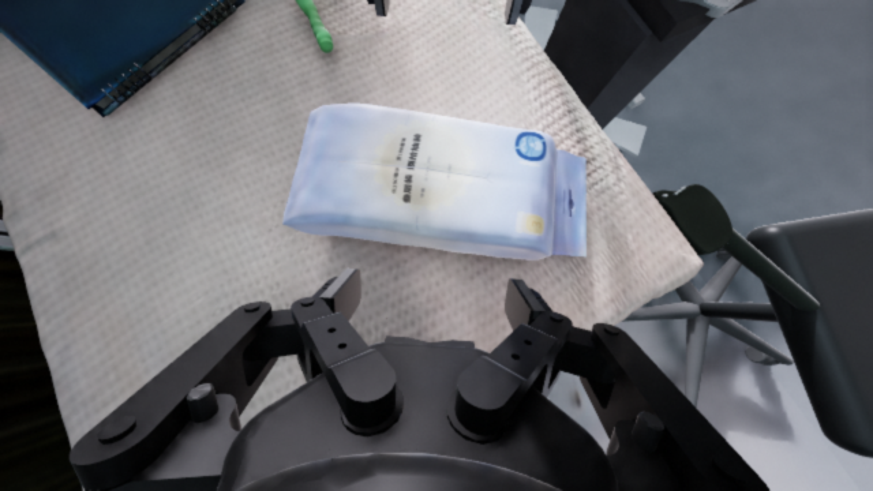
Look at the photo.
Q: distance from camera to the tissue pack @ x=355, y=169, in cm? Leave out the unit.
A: 20.5
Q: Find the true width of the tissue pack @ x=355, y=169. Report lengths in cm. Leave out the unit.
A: 11.1
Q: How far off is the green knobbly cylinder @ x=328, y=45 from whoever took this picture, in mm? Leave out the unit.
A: 292
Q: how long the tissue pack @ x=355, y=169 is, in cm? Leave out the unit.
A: 26.6
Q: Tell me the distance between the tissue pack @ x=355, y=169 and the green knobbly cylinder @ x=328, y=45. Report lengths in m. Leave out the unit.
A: 0.197
